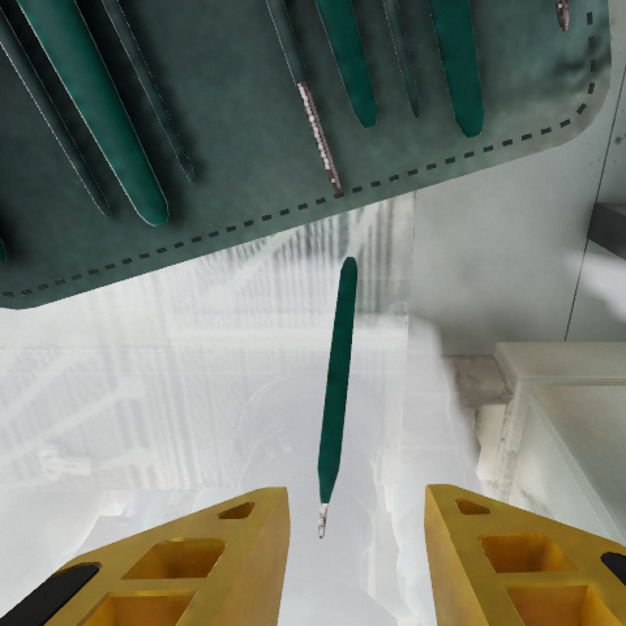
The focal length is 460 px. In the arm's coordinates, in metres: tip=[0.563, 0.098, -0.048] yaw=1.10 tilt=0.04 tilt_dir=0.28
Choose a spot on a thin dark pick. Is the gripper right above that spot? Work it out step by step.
Thin dark pick: pixel (77, 162)
Going straight down, the gripper lands at: (353, 422)
Offset right in the image ≈ -0.047 m
Offset up in the image ≈ 0.065 m
Image right, in the arm's axes = (cos(yaw), sin(yaw)) = (cos(1.10), sin(1.10)) = (0.454, 0.891)
Image up, in the arm's axes = (-sin(yaw), cos(yaw)) = (-0.891, 0.454)
Move = offset right × image right + offset up × image up = -0.047 × (0.454, 0.891) + 0.065 × (-0.891, 0.454) = (-0.079, -0.012) m
Goal = tip + move = (0.563, 0.098) + (-0.079, -0.012) = (0.484, 0.086) m
Distance to move = √((-0.079)² + (-0.012)²) = 0.080 m
Lined up (within 0.02 m)? 0.080 ≥ 0.02, so no
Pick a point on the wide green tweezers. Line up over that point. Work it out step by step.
Wide green tweezers: pixel (51, 16)
Going straight down, the gripper lands at: (353, 422)
Offset right in the image ≈ -0.044 m
Offset up in the image ≈ 0.086 m
Image right, in the arm's axes = (cos(yaw), sin(yaw)) = (cos(1.10), sin(1.10)) = (0.454, 0.891)
Image up, in the arm's axes = (-sin(yaw), cos(yaw)) = (-0.891, 0.454)
Move = offset right × image right + offset up × image up = -0.044 × (0.454, 0.891) + 0.086 × (-0.891, 0.454) = (-0.097, 0.000) m
Goal = tip + move = (0.563, 0.098) + (-0.097, 0.000) = (0.466, 0.098) m
Distance to move = √((-0.097)² + 0.000²) = 0.097 m
Lined up before the move (within 0.02 m)? 0.097 ≥ 0.02, so no
